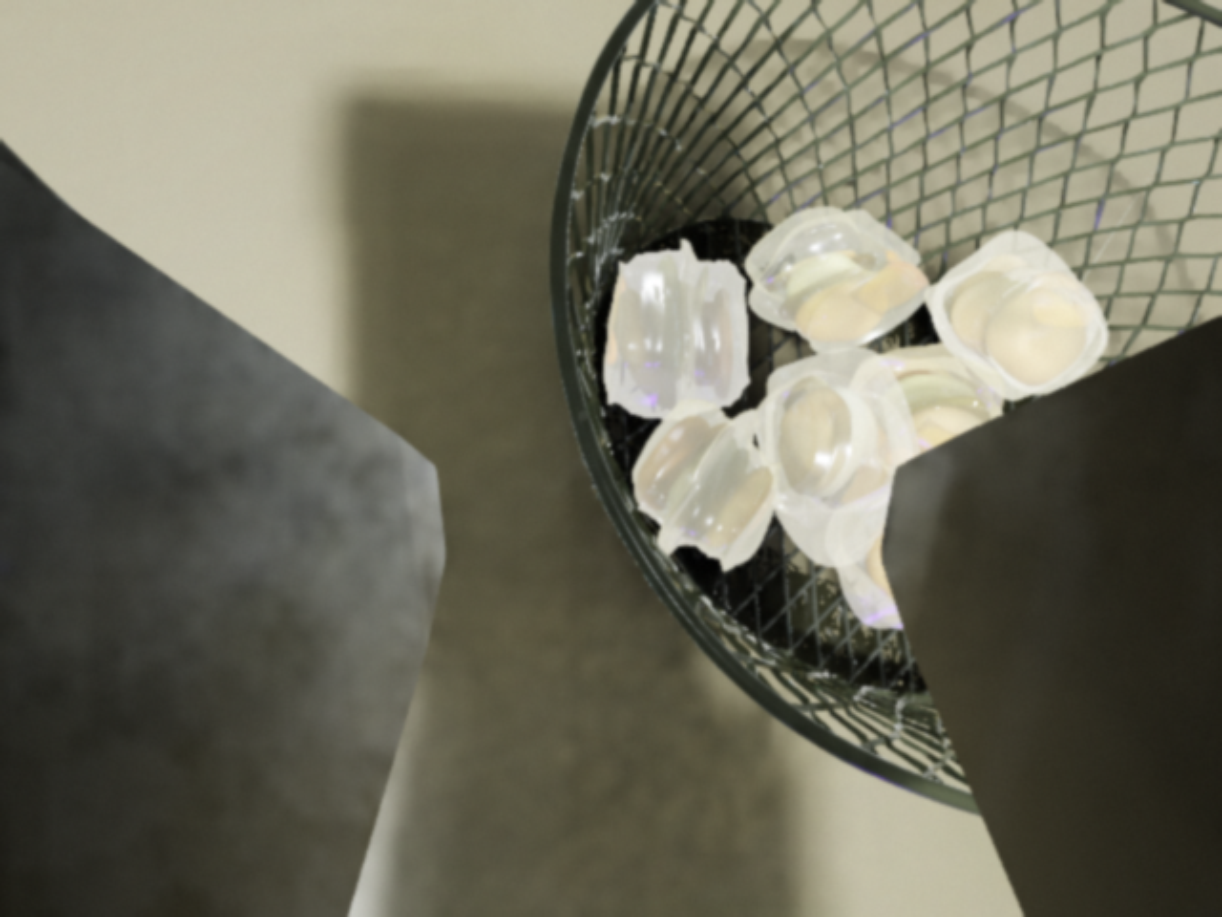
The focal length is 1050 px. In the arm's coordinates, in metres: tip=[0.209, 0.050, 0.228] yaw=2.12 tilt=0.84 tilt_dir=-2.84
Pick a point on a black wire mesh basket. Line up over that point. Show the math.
Black wire mesh basket: pixel (785, 604)
Going straight down, the gripper lands at: (461, 613)
Error right in the picture ≈ 0.083 m
Error up in the picture ≈ 0.004 m
Picture right, in the arm's axes = (cos(yaw), sin(yaw)) = (cos(2.12), sin(2.12)) = (-0.522, 0.853)
Picture up, in the arm's axes = (-sin(yaw), cos(yaw)) = (-0.853, -0.522)
Move = error right × picture right + error up × picture up = 0.083 × (-0.522, 0.853) + 0.004 × (-0.853, -0.522) = (-0.047, 0.069) m
New position = tip + move = (0.209, 0.050) + (-0.047, 0.069) = (0.162, 0.119) m
Distance to move = √((-0.047)² + 0.069²) = 0.083 m
Already lined up (within 0.02 m)? 0.083 ≥ 0.02, so no
